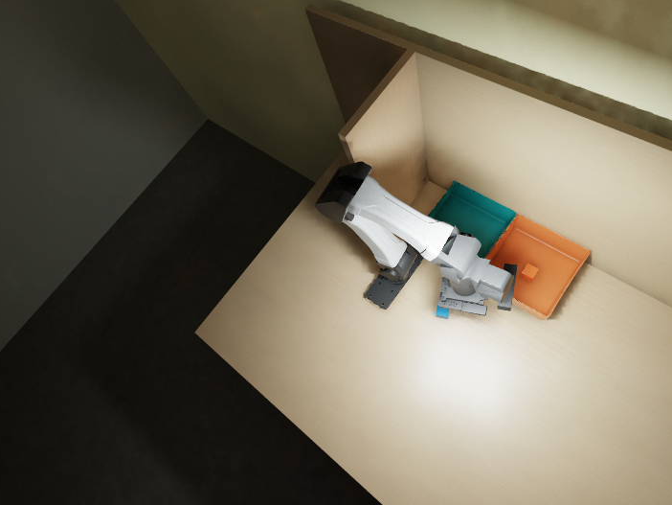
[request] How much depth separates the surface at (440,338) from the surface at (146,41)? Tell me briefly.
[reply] Looks like 1.03 meters.
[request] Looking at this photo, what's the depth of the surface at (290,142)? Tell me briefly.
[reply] Looks like 1.95 meters.
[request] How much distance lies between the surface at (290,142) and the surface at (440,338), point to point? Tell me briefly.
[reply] Roughly 1.22 meters.
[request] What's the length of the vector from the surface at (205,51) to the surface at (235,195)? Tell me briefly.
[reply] About 0.78 meters apart.
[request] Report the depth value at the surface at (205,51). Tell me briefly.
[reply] 1.71 meters.
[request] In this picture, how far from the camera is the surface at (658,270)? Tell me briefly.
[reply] It's about 0.89 meters away.
